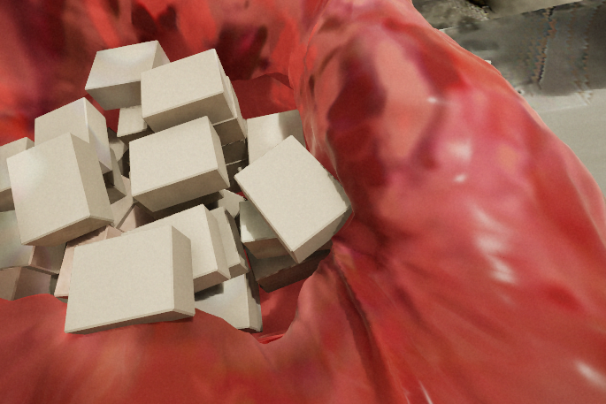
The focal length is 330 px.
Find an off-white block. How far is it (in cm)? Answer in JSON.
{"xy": [106, 298], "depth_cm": 10.2}
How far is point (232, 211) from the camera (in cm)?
16.4
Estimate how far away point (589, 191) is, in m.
0.091
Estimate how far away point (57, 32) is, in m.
0.163
